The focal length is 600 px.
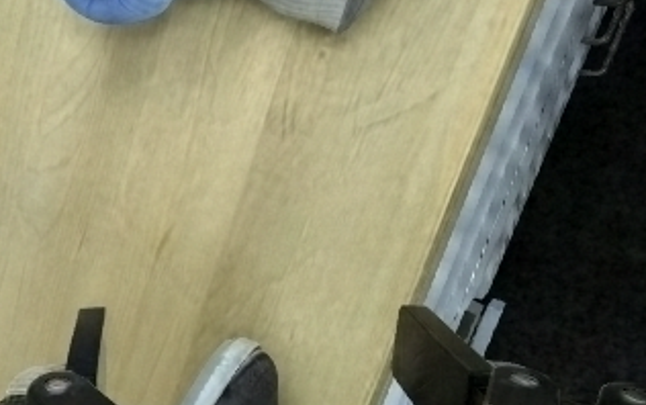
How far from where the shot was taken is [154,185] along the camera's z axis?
36.6 cm

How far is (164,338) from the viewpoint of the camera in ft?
1.173

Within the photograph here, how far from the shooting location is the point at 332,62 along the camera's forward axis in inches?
13.37

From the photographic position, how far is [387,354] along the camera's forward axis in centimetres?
32.1

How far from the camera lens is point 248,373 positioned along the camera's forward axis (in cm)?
28.4

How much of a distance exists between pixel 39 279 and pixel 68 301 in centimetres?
3.1

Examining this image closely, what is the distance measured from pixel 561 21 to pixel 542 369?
2.526 feet

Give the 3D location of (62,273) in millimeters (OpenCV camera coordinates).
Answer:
(-181, 48, 383)

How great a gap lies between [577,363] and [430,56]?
922 millimetres

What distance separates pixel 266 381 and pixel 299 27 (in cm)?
19.2

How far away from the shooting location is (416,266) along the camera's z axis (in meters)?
0.321

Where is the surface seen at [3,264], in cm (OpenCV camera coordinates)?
(-23.8, 4.5, 40.0)

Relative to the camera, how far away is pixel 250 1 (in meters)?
0.355

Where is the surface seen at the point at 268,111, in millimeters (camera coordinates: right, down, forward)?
(-35, -51, 348)

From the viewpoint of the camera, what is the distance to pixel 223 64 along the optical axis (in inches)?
14.08

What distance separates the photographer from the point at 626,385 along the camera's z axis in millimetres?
134
